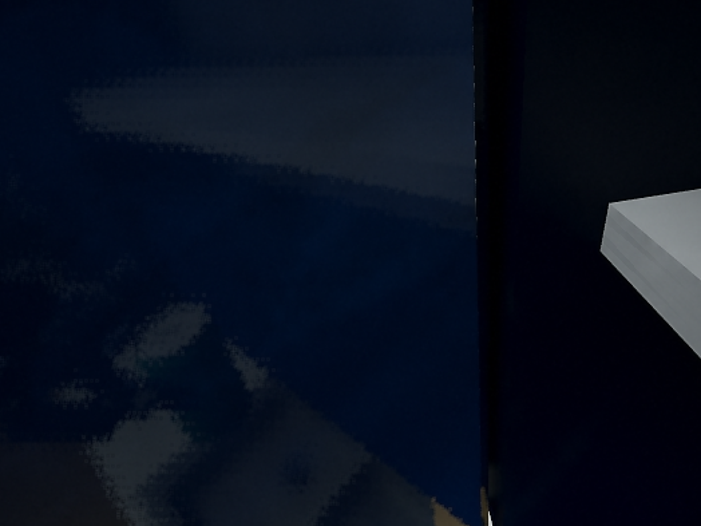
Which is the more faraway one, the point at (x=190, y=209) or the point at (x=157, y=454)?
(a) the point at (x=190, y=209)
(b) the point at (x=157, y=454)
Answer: (b) the point at (x=157, y=454)
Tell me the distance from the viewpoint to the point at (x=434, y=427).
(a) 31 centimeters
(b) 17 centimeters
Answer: (b) 17 centimeters
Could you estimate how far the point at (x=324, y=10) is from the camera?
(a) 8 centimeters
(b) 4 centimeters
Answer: (a) 8 centimeters
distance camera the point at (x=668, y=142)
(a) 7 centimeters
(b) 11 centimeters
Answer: (b) 11 centimeters
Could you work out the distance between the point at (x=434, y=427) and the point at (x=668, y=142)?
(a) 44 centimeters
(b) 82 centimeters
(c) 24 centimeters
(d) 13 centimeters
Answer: (d) 13 centimeters
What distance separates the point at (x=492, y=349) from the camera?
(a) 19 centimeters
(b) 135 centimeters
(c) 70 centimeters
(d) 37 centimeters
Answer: (a) 19 centimeters
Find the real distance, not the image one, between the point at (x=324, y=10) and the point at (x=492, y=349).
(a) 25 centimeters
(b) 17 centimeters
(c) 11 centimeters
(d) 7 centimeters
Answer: (b) 17 centimeters
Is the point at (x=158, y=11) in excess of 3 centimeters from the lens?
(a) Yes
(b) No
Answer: (a) Yes
